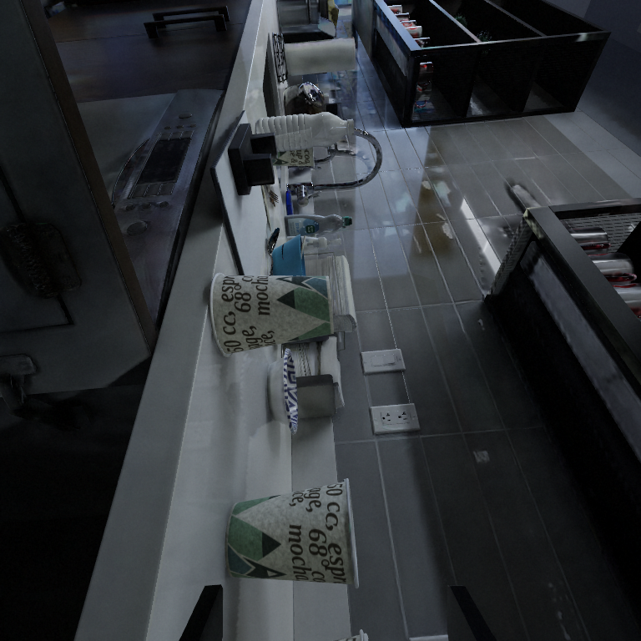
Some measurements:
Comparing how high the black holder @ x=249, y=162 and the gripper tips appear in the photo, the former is higher.
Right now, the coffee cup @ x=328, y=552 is 0.17m from the gripper tips.
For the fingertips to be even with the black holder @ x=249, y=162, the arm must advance 0.28m.
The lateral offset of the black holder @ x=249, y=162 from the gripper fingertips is 0.09m to the left.
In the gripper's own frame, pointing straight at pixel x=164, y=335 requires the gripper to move up.
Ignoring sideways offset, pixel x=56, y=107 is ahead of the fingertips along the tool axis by 0.06m.
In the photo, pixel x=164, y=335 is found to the left of the gripper.
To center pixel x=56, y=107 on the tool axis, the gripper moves 0.17m to the left and 0.24m up.
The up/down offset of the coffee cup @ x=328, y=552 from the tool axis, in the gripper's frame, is 0.08m down.
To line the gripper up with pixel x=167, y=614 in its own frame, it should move 0.09m to the left and 0.06m down.
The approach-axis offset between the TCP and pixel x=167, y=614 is 0.06m.
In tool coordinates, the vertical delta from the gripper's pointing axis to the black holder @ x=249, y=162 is 0.32m up.
